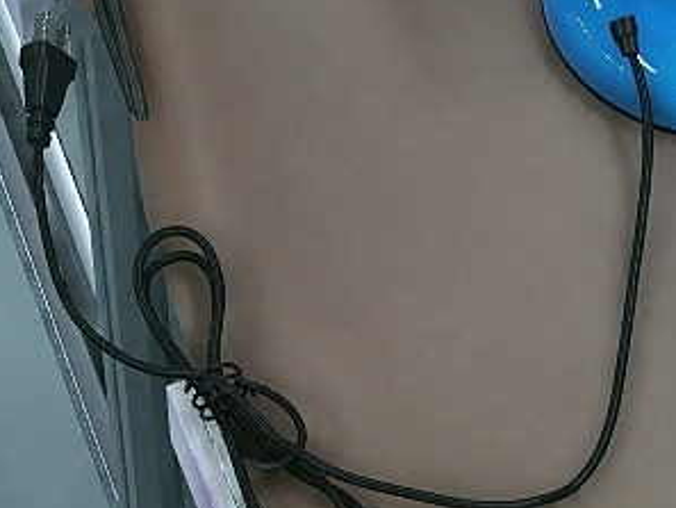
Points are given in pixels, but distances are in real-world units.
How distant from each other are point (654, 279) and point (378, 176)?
0.12 metres

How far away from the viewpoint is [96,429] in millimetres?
2222

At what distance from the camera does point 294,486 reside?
155.1 cm

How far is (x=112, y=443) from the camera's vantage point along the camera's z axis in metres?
2.13

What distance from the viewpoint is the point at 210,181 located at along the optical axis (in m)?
1.63

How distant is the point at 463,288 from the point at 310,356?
0.07 meters

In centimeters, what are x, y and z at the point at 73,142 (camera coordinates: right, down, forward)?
(-16.1, -6.8, 254.0)

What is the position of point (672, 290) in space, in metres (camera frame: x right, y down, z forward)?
(0.127, 0.014, 1.597)

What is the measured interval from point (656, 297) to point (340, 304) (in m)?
0.12

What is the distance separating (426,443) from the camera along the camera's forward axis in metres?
1.56

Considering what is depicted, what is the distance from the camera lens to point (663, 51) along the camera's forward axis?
1.62 meters

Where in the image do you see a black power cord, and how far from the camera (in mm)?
(44, 60), 1630 mm

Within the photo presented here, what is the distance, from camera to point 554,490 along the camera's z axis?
154.9 centimetres

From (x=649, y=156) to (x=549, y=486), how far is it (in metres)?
0.14

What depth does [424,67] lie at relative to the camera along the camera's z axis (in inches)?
65.14
